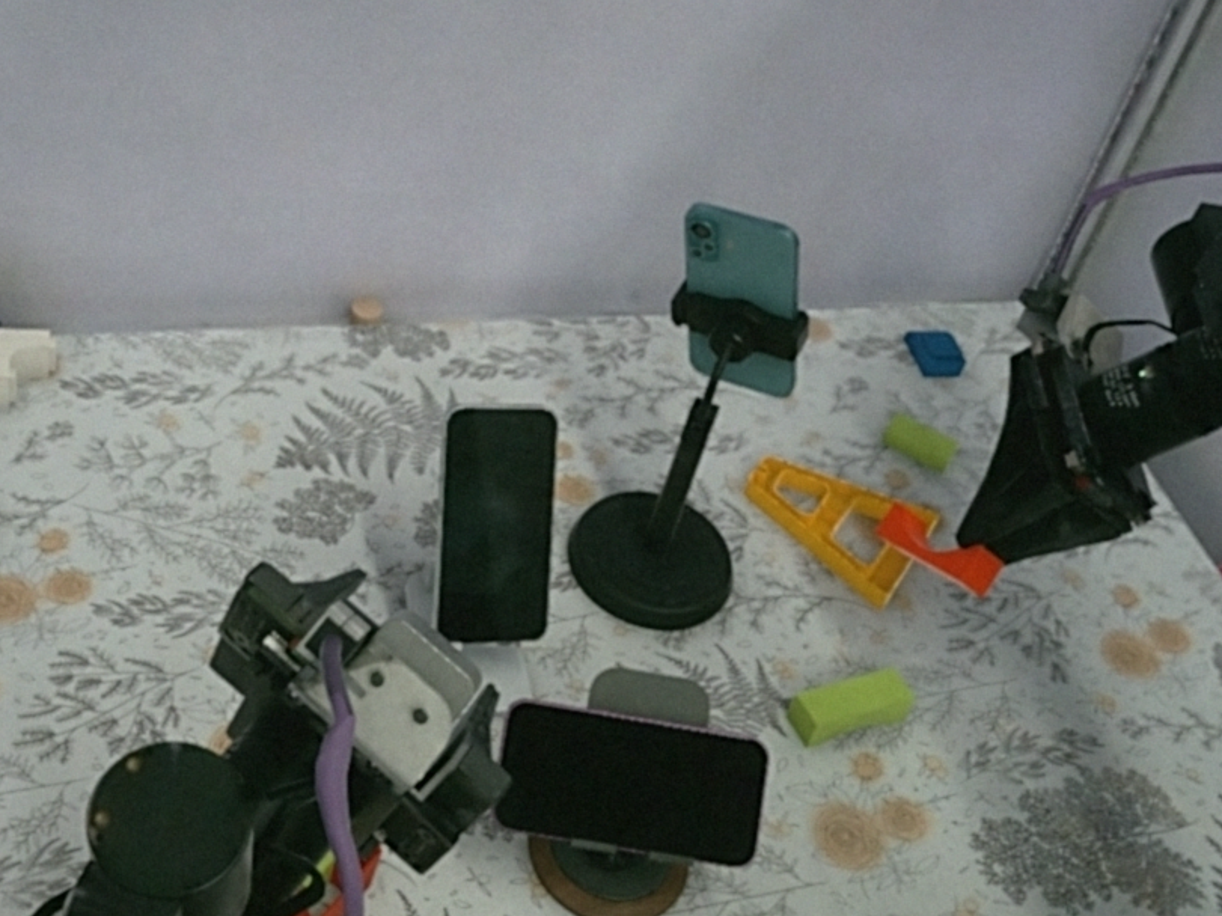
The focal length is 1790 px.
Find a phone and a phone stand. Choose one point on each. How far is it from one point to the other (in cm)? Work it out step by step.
Phone: at (570, 791), depth: about 97.8 cm
Phone stand: at (650, 892), depth: about 101.7 cm
Difference across the image: about 8.4 cm
Depth difference = 101.7 - 97.8 = 3.9 cm
Distance = sqrt(difference across the image^2 + depth difference^2) = sqrt(8.4^2 + 3.9^2) = 9.3 cm
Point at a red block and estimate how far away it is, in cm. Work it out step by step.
Position in the image: (957, 564)
Opposite edges: (884, 517), (994, 579)
Span in pixels = sqrt((994 - 884)^2 + (579 - 517)^2) = 126 px
Physical span: about 7.8 cm
Distance = focal length * physical span / span in pixels = 1790 * 7.8 / 126 = 110.8 cm
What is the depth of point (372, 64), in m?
1.235
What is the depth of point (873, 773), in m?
1.114
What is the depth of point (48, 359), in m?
1.264
